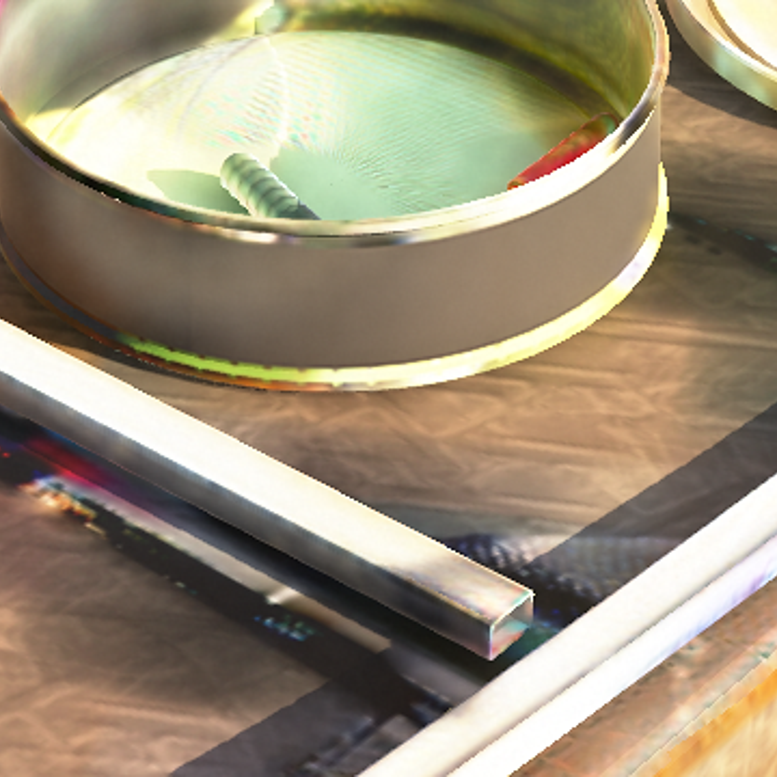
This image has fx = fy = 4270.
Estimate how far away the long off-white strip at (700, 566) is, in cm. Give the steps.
Physical span ≈ 1.4 cm
Endpoints: (682, 541), (731, 608)
Span in the image = √((731 − 682)² + (608 − 541)²) = 83 px
Distance = focal length × physical span / span in the image = 4270 × 1.4 / 83 = 72.0 cm
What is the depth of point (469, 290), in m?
0.783
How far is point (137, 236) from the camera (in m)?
0.781
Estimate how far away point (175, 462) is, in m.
0.760
